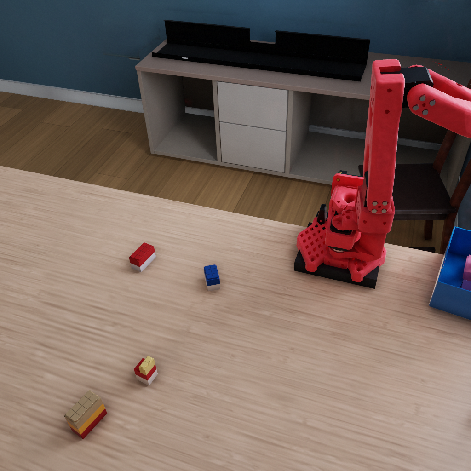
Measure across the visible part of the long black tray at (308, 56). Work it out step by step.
Actual span ≈ 79.5 cm
Edges: (166, 36), (367, 60)
Span in pixels = sqrt((367 - 166)^2 + (60 - 36)^2) = 202 px
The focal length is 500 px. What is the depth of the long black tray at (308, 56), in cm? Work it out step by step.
Depth = focal length * actual span / span in pixels = 500 * 79.5 / 202 = 196.8 cm
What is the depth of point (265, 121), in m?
1.849
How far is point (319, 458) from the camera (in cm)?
45.2
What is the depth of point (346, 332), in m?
0.554
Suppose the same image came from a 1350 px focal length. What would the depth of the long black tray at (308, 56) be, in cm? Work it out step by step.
Depth = focal length * actual span / span in pixels = 1350 * 79.5 / 202 = 531.3 cm
